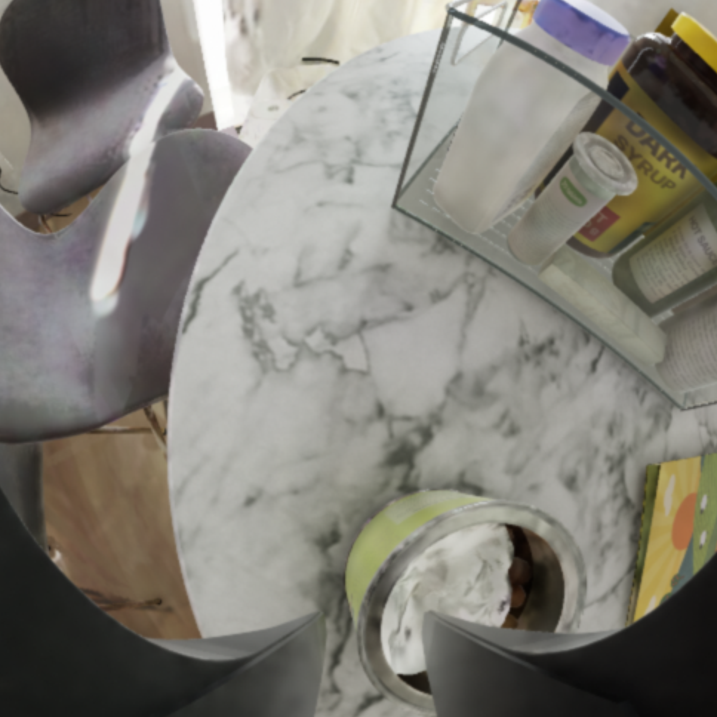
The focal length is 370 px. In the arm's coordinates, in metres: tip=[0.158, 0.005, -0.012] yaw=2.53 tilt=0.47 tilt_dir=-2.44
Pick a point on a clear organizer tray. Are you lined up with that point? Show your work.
Clear organizer tray: at (636, 200)
Spot straight below the gripper: (372, 617)
Offset right in the picture ~ 0.101 m
Offset up in the picture ~ 0.140 m
Picture right, in the arm's axes = (cos(yaw), sin(yaw)) = (cos(2.53), sin(2.53)) = (-0.819, 0.574)
Picture up, in the arm's axes = (-sin(yaw), cos(yaw)) = (-0.574, -0.819)
Move = offset right * picture right + offset up * picture up = 0.101 * (-0.819, 0.574) + 0.140 * (-0.574, -0.819) = (-0.163, -0.057) m
Goal = tip + move = (0.158, 0.005) + (-0.163, -0.057) = (-0.005, -0.052) m
Distance to move = sqrt((-0.163)**2 + (-0.057)**2) = 0.173 m
Lined up (within 0.02 m)? 0.173 >= 0.02, so no
